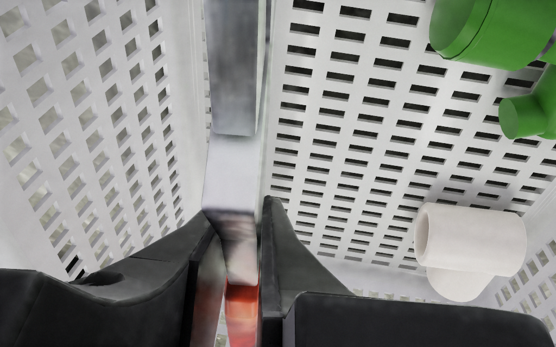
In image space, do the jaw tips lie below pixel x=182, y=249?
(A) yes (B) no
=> B
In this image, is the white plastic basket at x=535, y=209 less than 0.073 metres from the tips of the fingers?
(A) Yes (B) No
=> B
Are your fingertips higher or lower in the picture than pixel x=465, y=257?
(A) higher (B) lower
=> A
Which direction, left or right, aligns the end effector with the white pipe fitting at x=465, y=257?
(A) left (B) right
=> B
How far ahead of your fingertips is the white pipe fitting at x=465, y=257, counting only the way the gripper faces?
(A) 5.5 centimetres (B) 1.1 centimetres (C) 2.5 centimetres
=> C
